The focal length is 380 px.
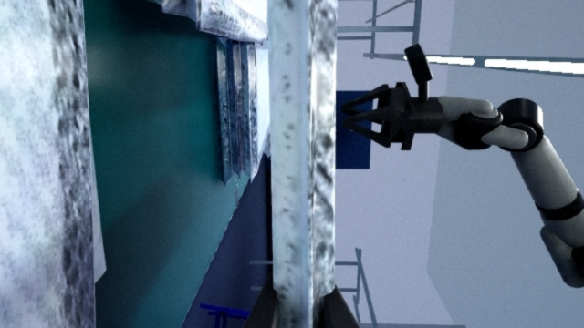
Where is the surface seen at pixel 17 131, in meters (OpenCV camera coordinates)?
(-0.084, -0.010, 0.116)

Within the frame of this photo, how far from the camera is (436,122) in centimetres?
56.7

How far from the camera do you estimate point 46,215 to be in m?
0.129

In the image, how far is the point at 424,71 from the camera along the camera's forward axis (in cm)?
52.0

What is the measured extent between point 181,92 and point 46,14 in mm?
259

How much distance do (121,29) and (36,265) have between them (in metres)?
0.189

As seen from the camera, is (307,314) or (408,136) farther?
(408,136)

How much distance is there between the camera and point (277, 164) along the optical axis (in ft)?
0.347

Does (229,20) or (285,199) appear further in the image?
(229,20)

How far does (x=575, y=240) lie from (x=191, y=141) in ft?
2.023

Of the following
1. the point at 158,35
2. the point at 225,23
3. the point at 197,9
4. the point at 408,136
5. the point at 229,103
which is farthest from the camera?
the point at 408,136

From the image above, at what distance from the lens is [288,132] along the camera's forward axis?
10.3 cm

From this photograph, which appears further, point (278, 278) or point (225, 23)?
point (225, 23)

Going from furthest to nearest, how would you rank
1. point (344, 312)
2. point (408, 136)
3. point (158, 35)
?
point (408, 136), point (158, 35), point (344, 312)

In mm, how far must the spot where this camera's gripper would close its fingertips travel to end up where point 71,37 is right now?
123

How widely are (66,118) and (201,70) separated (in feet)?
1.092

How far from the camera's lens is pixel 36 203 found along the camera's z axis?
12.5 cm

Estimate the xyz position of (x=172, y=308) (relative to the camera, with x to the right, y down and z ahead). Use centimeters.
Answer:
(-11.4, 13.9, 36.3)

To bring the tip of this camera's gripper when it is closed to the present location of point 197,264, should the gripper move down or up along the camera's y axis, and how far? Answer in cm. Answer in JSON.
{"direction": "down", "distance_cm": 7.7}

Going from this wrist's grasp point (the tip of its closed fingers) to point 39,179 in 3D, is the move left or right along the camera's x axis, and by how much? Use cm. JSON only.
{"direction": "left", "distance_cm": 8.6}

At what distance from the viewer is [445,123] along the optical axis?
0.579 meters

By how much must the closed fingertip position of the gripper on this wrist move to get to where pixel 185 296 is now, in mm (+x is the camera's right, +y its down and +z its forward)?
(-115, 99, 272)

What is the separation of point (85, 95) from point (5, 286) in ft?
0.245

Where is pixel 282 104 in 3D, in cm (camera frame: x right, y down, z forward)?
(-0.3, -1.6, 10.2)

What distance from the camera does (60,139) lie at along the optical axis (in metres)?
0.136

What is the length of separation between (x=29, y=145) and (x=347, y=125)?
0.494 metres

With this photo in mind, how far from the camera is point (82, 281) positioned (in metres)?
0.152
